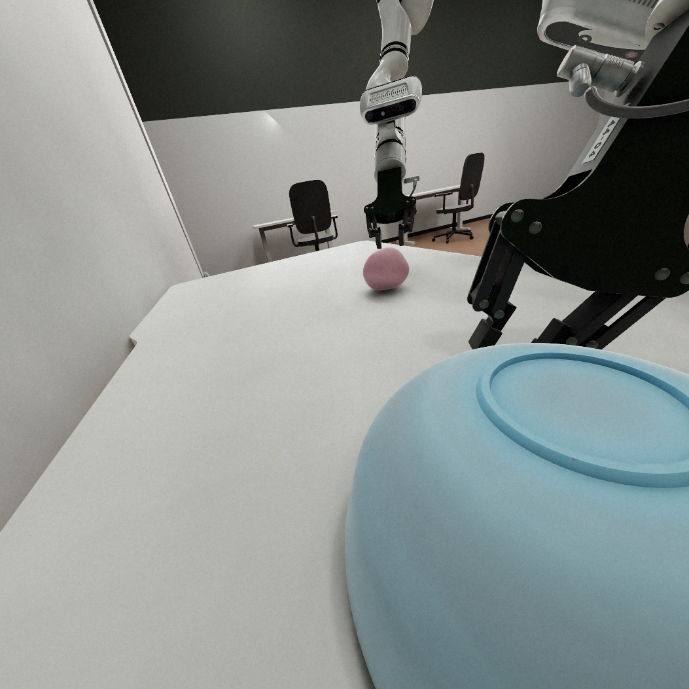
estimated depth of the pink peach near (376, 275) ... 15.0 inches
estimated depth of pixel (444, 353) ... 9.3 inches
estimated depth of pixel (17, 390) ... 8.5 inches
estimated depth of pixel (84, 468) ... 7.2 inches
estimated depth of pixel (173, 521) ... 5.5 inches
estimated depth of pixel (530, 276) ... 14.5 inches
